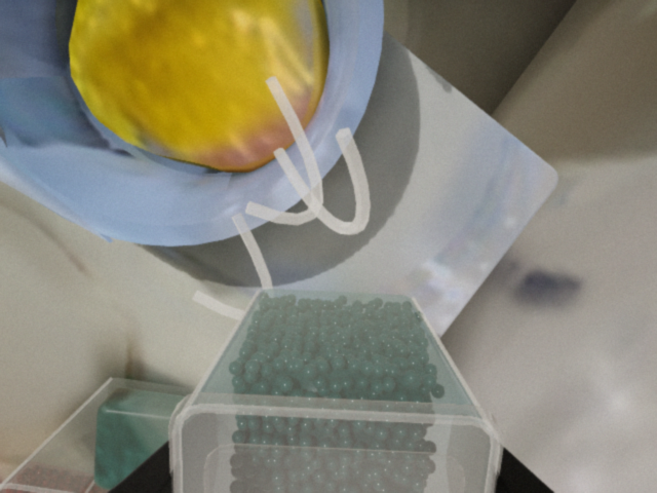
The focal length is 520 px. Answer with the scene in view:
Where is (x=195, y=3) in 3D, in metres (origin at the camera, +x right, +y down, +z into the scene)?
(-0.038, -0.070, 0.150)

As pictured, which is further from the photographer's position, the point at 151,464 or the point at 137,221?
the point at 137,221

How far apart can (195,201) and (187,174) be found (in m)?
0.02

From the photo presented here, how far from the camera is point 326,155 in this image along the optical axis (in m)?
0.14

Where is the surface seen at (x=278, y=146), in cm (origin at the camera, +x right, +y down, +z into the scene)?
(-1.6, -3.1, 16.2)

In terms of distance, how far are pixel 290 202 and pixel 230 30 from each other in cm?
5.5

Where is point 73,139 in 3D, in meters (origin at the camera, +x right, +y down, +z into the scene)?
(-0.080, -0.034, 0.162)

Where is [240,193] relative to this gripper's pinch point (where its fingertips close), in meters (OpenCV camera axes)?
(-0.027, -0.057, 0.043)

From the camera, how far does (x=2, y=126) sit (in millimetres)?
144

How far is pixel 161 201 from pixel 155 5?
5.7 cm

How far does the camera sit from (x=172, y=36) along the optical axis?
0.499ft

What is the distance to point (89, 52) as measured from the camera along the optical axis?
155mm

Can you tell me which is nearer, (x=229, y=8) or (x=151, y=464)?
(x=151, y=464)

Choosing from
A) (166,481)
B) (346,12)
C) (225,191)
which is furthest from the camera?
(225,191)

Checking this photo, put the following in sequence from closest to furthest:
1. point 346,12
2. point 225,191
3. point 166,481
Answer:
1. point 166,481
2. point 346,12
3. point 225,191

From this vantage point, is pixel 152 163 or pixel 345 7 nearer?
pixel 345 7

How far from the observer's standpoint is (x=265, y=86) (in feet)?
0.51

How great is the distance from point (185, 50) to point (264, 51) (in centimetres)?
2.3

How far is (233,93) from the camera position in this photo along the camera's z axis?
15.5 cm

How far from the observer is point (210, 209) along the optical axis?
0.498 feet

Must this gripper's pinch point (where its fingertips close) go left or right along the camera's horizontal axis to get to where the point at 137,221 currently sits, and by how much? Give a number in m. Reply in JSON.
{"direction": "left", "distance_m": 0.055}

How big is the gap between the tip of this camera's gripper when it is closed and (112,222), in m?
0.09

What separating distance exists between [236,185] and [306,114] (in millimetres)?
31

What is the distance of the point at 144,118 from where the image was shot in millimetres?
159

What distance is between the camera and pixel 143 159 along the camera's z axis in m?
0.18

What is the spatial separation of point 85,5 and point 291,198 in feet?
0.28

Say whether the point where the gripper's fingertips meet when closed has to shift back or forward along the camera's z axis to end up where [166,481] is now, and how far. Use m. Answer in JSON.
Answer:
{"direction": "back", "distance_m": 0.032}
